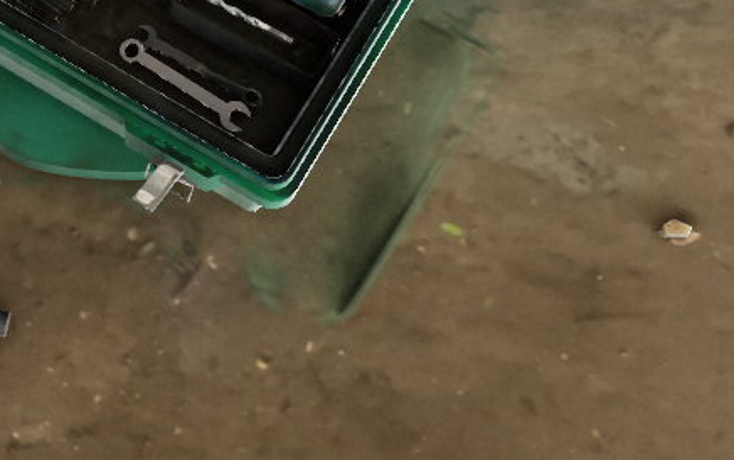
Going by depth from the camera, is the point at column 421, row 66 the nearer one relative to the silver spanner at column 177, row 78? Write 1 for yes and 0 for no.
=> 0
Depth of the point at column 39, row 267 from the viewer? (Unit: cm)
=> Approximately 103.6 cm.
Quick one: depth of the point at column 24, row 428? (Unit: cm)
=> Approximately 99.0 cm.
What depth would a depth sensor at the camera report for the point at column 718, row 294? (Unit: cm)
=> Approximately 109.8 cm.
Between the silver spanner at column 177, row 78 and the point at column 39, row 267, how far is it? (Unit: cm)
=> Approximately 18.7 cm.
